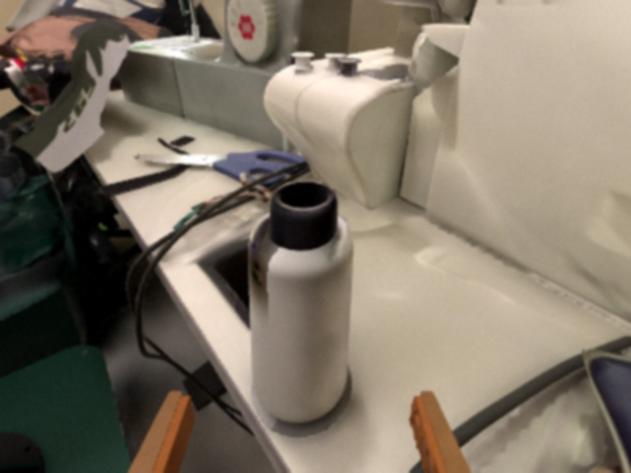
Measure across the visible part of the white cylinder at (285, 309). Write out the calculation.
Physical span ≈ 4.2 cm
Edges: (249, 309), (350, 309)
Span in pixels = 350 − 249 = 101 px
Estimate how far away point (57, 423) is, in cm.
67.0
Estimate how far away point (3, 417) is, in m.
0.68
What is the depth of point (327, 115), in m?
0.28
